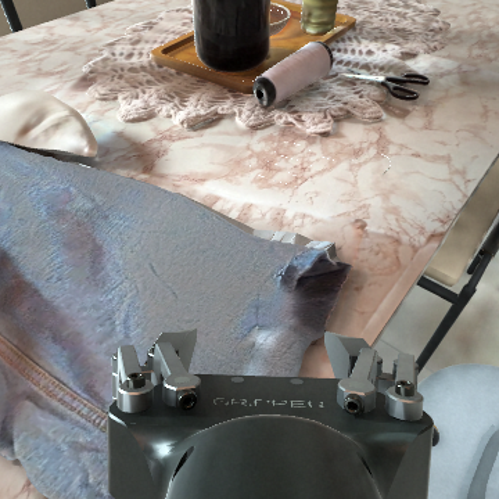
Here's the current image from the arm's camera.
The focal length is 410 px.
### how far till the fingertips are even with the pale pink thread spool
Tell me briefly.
Roughly 331 mm ahead of the tips.

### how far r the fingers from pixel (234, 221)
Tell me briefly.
Around 189 mm to pixel (234, 221).

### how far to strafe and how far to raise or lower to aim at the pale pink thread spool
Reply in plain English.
Needs 43 mm to the right and 234 mm up to point at the pale pink thread spool.

